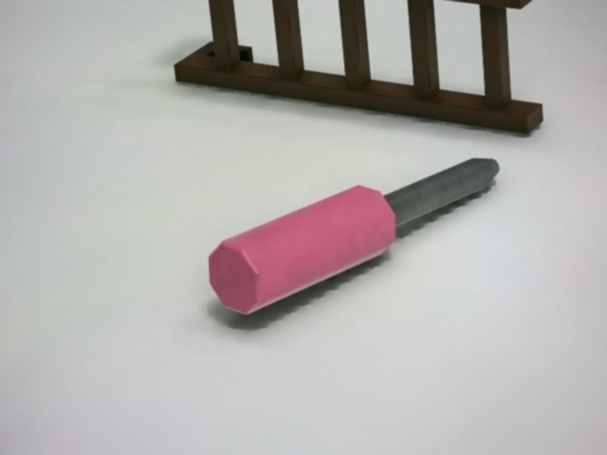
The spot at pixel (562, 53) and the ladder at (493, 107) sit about 0.041 m from each other.
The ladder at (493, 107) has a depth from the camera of 0.439 m.
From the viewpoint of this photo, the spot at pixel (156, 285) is 0.393 m away.
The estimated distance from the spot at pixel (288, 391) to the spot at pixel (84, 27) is 0.181 m.
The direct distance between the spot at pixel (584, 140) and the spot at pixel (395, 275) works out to 0.063 m.
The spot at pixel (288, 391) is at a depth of 0.355 m.
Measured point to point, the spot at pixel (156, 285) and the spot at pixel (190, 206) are 0.032 m apart.
